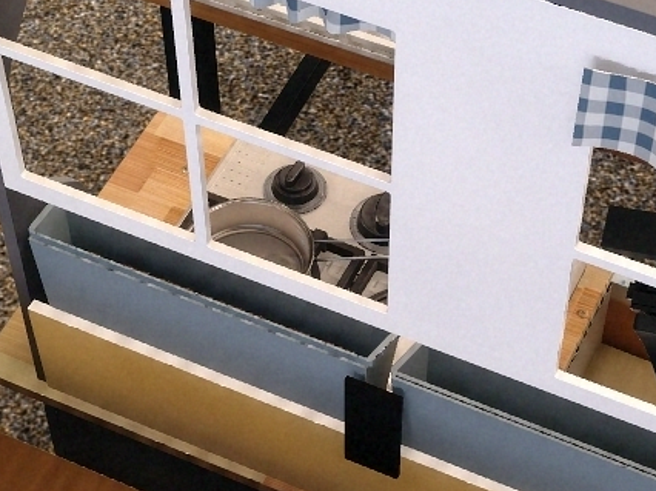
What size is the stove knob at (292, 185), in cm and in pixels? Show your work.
Physical span ~ 3.4 cm
Edges: (274, 195), (314, 175)
Span in the image = sqrt((314 - 274)**2 + (195 - 175)**2) = 45 px
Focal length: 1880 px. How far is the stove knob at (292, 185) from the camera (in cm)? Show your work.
Depth = focal length * physical span / span in the image = 1880 * 3.4 / 45 = 142.0 cm
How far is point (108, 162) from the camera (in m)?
2.18
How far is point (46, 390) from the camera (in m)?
1.35
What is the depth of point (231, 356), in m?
1.22
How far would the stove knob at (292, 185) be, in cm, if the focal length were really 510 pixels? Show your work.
Depth = focal length * physical span / span in the image = 510 * 3.4 / 45 = 38.5 cm
